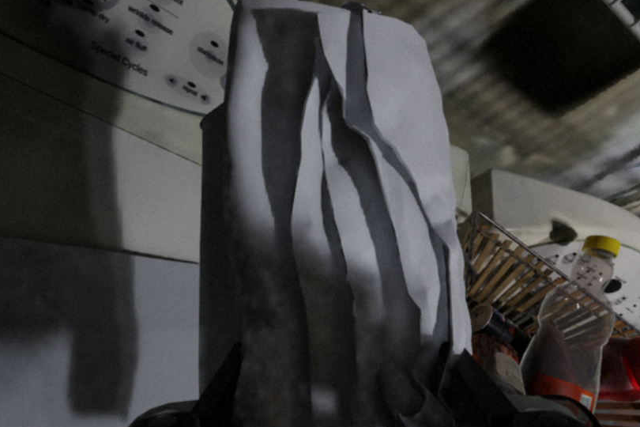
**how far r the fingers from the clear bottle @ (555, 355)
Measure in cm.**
40.5 centimetres

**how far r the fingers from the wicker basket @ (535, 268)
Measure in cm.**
43.3 centimetres

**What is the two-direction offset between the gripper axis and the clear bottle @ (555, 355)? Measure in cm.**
right: 23.2 centimetres and down: 13.0 centimetres

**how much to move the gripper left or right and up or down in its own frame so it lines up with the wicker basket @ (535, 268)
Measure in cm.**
right: 23.0 centimetres and down: 4.8 centimetres

